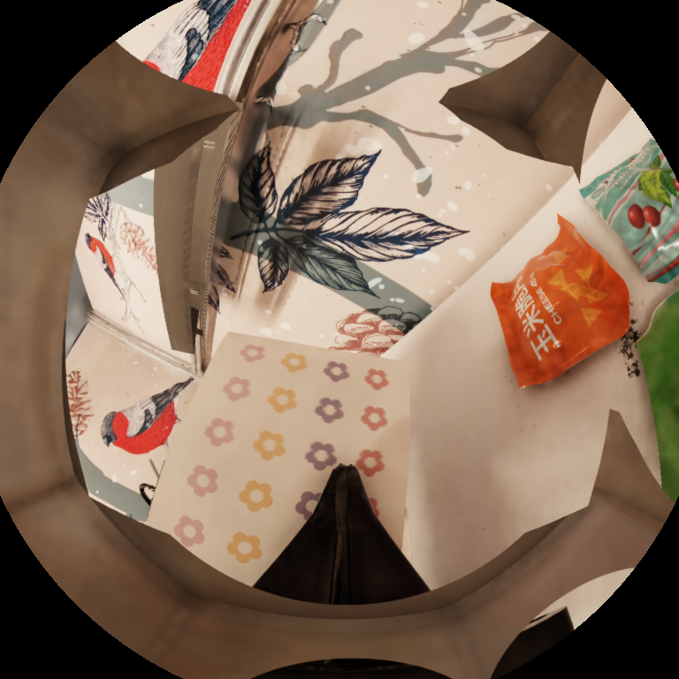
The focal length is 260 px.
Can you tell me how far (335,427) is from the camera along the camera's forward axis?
116 mm

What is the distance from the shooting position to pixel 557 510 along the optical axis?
11.0 centimetres

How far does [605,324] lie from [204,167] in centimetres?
43.7

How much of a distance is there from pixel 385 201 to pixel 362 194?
3.4cm

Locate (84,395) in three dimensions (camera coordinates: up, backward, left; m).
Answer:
(-0.190, -0.551, 0.864)

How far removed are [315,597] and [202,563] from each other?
4.4cm

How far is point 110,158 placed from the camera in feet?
0.032

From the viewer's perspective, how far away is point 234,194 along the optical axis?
333mm

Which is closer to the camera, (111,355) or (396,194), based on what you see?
(396,194)

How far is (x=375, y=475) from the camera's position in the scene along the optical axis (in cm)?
10.6

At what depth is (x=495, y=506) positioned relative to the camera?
16.3 centimetres

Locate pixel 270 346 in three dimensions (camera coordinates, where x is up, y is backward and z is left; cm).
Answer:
(-0.4, -13.8, 3.8)

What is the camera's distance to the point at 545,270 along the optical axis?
0.553 feet

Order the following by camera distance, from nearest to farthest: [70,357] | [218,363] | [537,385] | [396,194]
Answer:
[218,363] → [537,385] → [396,194] → [70,357]

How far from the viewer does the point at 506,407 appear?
0.676ft

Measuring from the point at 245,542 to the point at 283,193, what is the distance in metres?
0.387

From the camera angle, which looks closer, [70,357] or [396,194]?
[396,194]

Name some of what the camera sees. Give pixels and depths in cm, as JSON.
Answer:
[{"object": "dark hanging basket", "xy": [194, 222], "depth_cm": 30.9}, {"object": "orange snack bag", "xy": [560, 287], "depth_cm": 15.2}]
